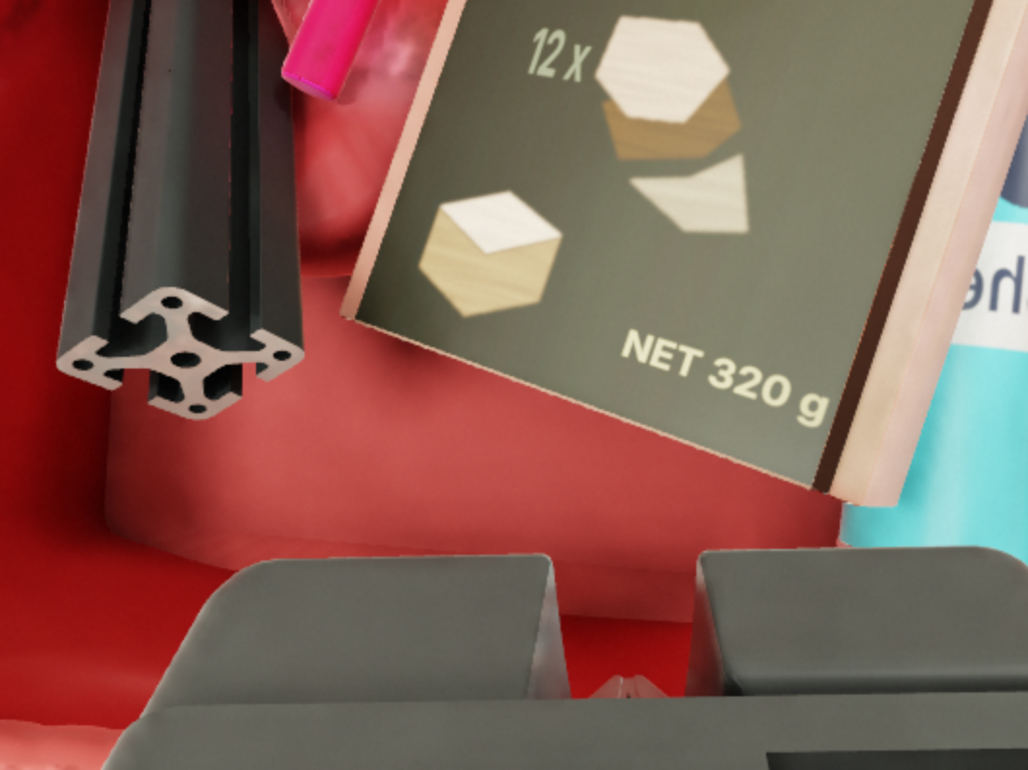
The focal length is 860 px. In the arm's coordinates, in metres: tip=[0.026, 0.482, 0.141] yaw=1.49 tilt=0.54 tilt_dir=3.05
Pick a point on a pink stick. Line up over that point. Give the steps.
Pink stick: at (344, 26)
Spot straight below the gripper: (622, 552)
Gap right in the image ≈ -0.075 m
Gap up in the image ≈ 0.159 m
Image right, in the arm's axes = (cos(yaw), sin(yaw)) = (cos(1.49), sin(1.49)) = (0.081, 0.997)
Image up, in the arm's axes = (-sin(yaw), cos(yaw)) = (-0.997, 0.081)
Move = gap right * image right + gap up * image up = -0.075 * (0.081, 0.997) + 0.159 * (-0.997, 0.081) = (-0.165, -0.062) m
New position = tip + move = (0.026, 0.482) + (-0.165, -0.062) = (-0.139, 0.420) m
Length of the move = sqrt((-0.165)^2 + (-0.062)^2) = 0.176 m
Already lined up (within 0.02 m)? 0.176 >= 0.02, so no
